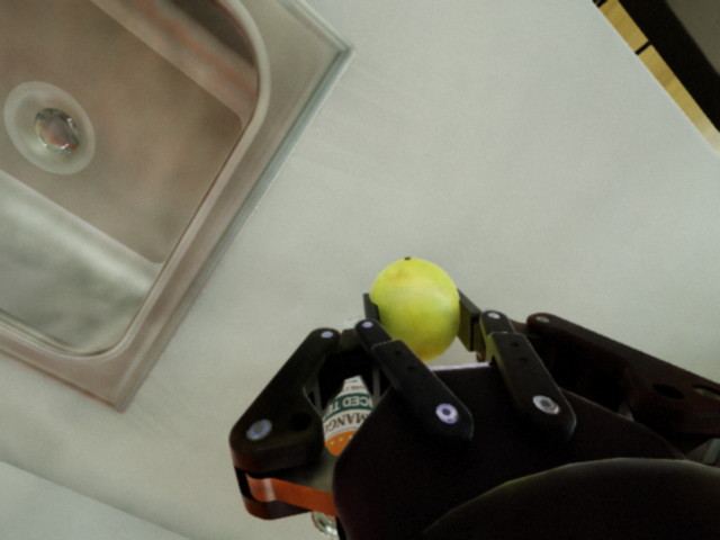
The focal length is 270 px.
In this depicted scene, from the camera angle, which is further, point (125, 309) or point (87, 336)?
point (125, 309)

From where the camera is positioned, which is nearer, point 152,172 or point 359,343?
point 359,343

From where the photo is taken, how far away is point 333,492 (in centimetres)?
6.0

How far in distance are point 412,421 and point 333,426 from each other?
0.395ft

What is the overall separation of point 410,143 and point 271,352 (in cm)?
20.4

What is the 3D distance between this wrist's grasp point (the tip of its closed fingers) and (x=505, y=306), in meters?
0.112

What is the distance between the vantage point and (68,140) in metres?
0.291

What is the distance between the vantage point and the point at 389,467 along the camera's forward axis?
61mm

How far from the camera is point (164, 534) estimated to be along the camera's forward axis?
294mm

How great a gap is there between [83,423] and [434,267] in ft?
1.162

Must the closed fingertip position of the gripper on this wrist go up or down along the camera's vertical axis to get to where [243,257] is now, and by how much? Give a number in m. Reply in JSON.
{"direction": "up", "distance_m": 0.031}

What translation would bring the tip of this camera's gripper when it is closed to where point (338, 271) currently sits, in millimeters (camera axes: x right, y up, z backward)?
(-48, 20, -47)

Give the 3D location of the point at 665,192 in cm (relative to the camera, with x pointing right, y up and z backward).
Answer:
(23.4, 5.9, -20.4)

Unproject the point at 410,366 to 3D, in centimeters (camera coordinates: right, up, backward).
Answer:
(1.6, -3.0, -8.4)

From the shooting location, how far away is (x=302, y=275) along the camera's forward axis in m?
0.216

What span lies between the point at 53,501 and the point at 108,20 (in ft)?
1.551

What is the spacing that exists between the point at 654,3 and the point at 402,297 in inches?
12.20

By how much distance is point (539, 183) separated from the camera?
0.200 m

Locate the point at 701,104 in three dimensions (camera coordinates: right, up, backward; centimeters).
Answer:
(30.8, 14.9, -24.0)

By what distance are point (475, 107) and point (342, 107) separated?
92 mm

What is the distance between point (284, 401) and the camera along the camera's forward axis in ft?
0.256

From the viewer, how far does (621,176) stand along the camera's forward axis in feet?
0.655

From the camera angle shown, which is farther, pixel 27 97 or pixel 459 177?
pixel 27 97

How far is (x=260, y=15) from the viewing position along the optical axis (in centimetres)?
16.6

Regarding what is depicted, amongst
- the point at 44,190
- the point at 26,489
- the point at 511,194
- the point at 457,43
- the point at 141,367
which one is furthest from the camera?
the point at 44,190

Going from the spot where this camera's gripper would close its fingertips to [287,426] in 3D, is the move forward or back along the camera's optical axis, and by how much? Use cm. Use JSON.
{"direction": "back", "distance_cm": 9.9}

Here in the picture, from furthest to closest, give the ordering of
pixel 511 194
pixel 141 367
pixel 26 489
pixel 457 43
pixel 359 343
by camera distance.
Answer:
pixel 26 489 → pixel 141 367 → pixel 511 194 → pixel 457 43 → pixel 359 343
